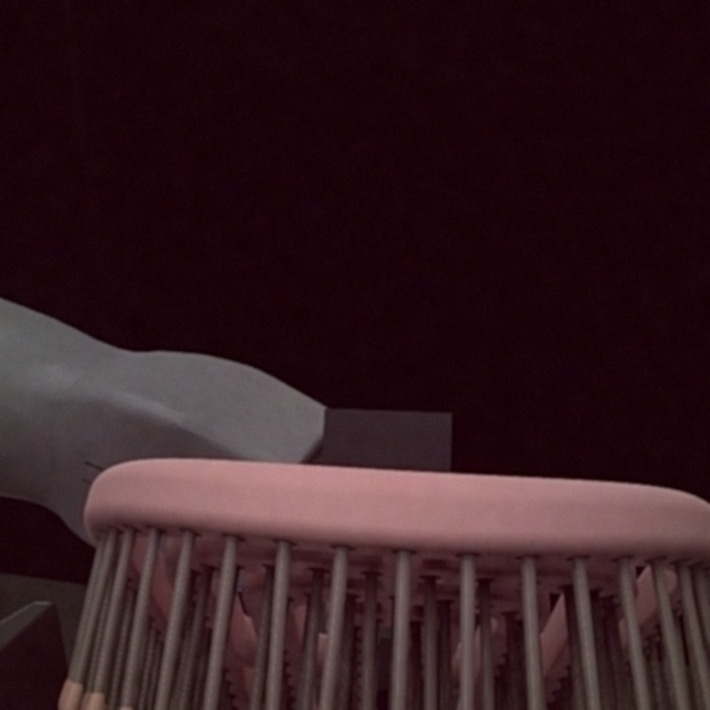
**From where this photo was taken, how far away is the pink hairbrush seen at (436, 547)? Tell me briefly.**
66 millimetres.

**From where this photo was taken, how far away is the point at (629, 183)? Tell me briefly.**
1172 millimetres.

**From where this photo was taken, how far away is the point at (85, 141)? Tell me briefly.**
1291 millimetres.

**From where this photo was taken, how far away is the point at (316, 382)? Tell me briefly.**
1343 millimetres.

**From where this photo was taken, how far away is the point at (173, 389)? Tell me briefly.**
417 millimetres.

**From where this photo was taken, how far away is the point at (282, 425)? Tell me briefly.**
422 millimetres.

